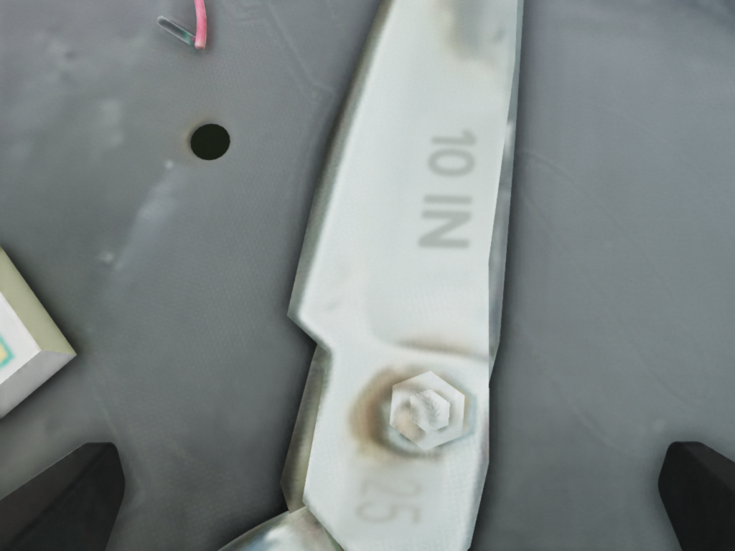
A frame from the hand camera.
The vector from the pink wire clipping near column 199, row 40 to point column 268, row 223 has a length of 5 centimeters.
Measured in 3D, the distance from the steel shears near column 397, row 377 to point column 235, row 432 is 4 centimeters.
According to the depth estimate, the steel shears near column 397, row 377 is 9 centimeters from the camera.
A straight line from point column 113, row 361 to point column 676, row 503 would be 10 centimeters long.
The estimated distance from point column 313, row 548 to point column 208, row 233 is 6 centimeters.
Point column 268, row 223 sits 11 centimeters from the camera.
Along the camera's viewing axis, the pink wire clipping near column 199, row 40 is 12 centimeters out.
